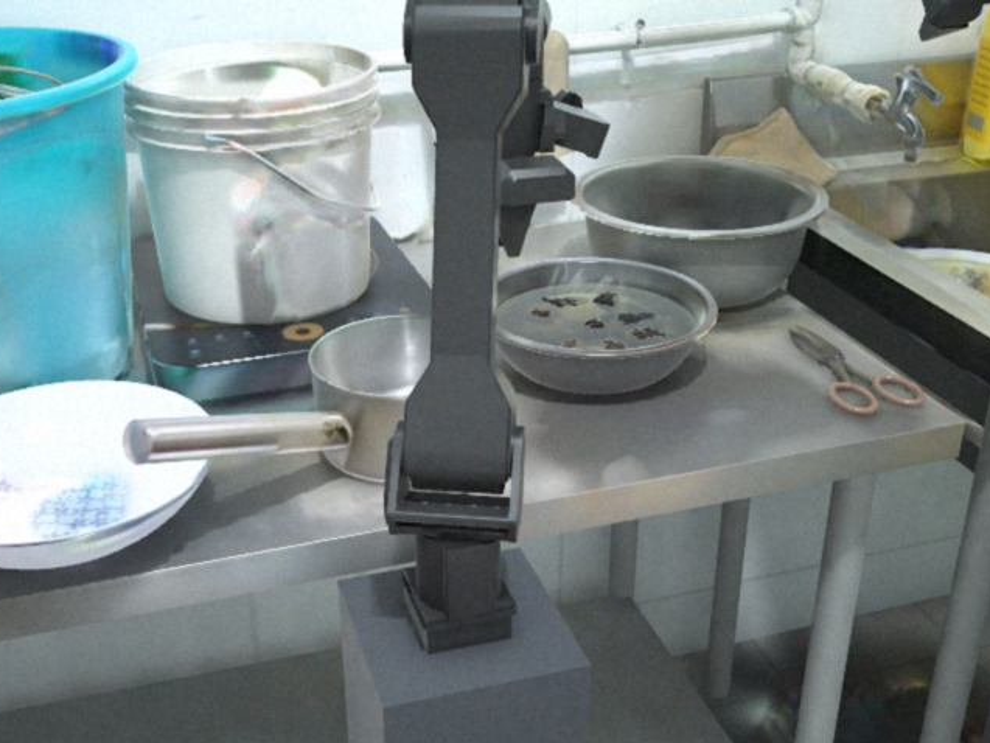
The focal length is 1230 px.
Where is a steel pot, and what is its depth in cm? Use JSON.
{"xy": [367, 359], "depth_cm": 110.3}
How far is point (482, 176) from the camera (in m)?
0.764
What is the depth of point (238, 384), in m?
1.125
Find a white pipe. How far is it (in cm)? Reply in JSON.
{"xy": [827, 87], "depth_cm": 145.5}
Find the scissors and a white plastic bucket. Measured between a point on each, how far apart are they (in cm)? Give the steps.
Scissors: at (819, 355), depth: about 118.5 cm
White plastic bucket: at (238, 213), depth: about 112.4 cm
Offset across the image: about 56.6 cm
Depth offset = 118.5 - 112.4 = 6.1 cm
Distance = sqrt(offset across the image^2 + depth offset^2) = sqrt(56.6^2 + 6.1^2) = 56.9 cm
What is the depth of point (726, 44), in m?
1.515
